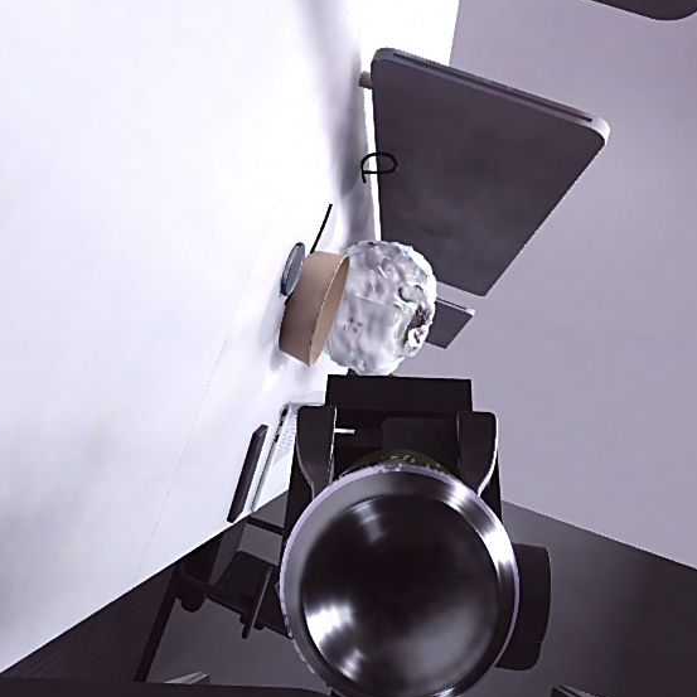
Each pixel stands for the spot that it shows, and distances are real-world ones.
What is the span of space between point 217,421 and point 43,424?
0.415 meters

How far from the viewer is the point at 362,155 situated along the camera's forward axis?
119.4 cm

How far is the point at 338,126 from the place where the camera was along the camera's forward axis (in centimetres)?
93.0

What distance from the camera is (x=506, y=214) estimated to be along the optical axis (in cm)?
126.0

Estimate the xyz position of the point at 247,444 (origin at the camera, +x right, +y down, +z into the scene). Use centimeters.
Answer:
(-15.5, 14.7, 106.1)

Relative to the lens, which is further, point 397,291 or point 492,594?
point 397,291

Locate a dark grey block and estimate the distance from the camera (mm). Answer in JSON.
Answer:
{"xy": [245, 487], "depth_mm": 1085}

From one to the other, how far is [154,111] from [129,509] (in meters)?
0.363

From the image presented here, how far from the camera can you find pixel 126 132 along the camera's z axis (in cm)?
39.5

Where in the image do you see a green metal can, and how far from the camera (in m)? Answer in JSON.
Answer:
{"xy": [405, 595], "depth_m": 0.167}

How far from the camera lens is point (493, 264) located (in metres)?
1.621

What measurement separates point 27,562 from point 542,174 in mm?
861

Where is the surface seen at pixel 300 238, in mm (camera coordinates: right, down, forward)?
(-65, -150, 936)

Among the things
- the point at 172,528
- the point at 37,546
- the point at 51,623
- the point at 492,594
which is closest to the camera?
the point at 492,594

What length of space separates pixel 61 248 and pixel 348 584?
278 millimetres

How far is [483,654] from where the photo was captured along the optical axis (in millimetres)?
155

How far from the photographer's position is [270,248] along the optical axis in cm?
79.7

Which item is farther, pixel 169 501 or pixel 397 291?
pixel 397 291

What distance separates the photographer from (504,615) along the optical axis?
0.520 ft

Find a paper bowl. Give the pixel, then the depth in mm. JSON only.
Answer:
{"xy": [315, 284], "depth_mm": 980}
